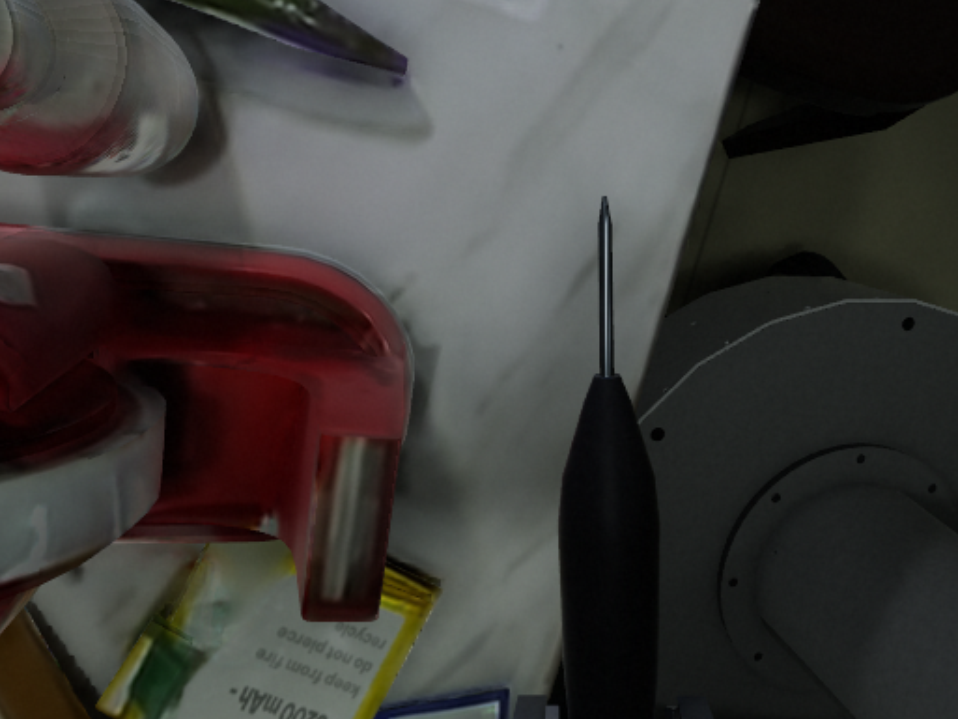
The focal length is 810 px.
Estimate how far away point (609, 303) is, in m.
0.107
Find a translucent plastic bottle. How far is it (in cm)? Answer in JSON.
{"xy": [116, 90], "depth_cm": 13.2}
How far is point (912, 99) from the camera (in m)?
0.579
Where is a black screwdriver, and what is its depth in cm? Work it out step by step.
Pixel: (613, 482)
Endpoints: (562, 485), (655, 485)
Apparent size = 655 - 562 = 93 px
True size ≈ 1.3 cm
Depth = focal length * true size / apparent size = 810 * 1.3 / 93 = 11.3 cm
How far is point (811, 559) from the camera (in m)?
0.680
